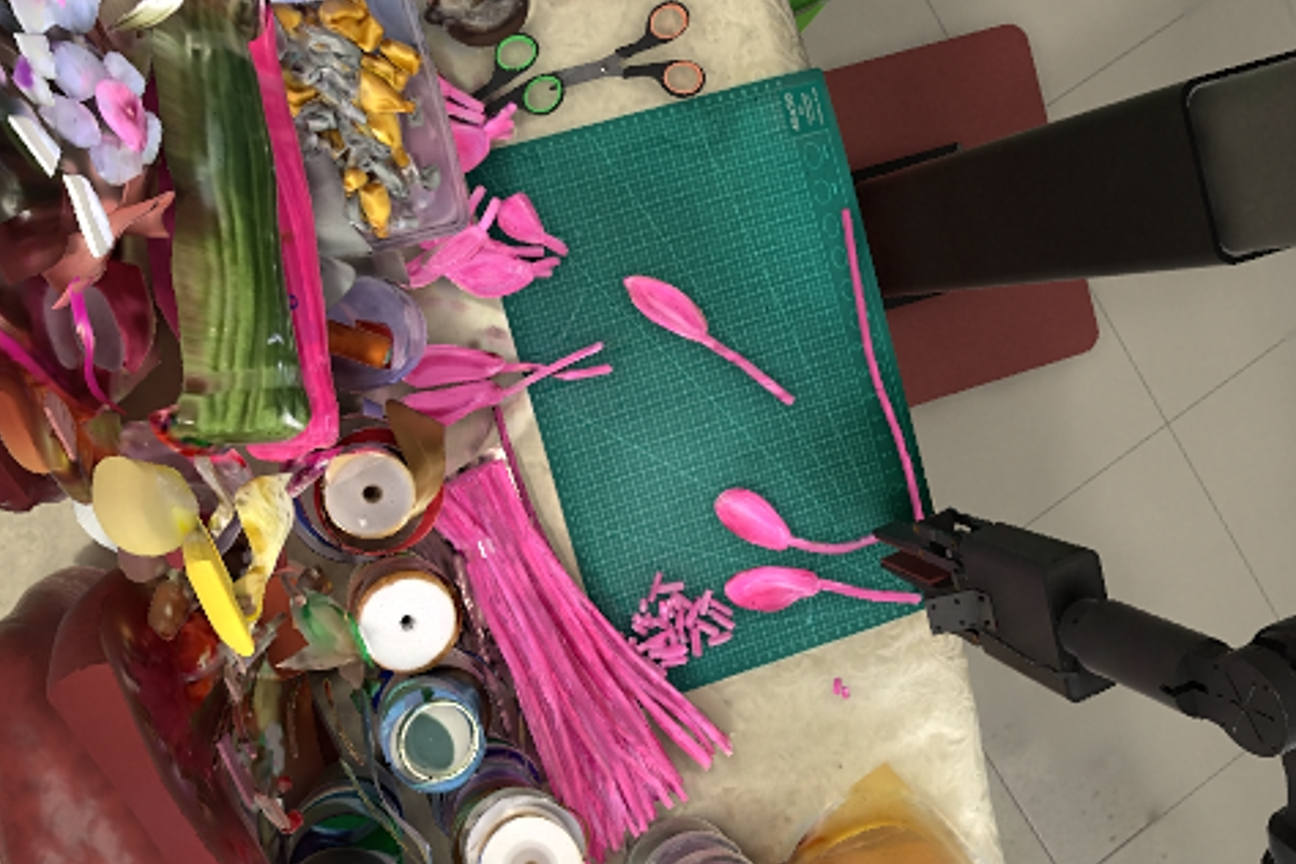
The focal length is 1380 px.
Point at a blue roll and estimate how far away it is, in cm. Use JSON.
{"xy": [389, 714], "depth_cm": 86.9}
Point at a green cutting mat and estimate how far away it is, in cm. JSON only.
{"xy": [654, 455], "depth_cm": 108.5}
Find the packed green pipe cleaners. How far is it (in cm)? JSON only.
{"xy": [239, 192], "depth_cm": 82.3}
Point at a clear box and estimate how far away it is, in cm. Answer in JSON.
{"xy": [378, 12], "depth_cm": 95.3}
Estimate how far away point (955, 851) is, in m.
1.139
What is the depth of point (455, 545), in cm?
102.5
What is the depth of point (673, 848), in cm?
104.7
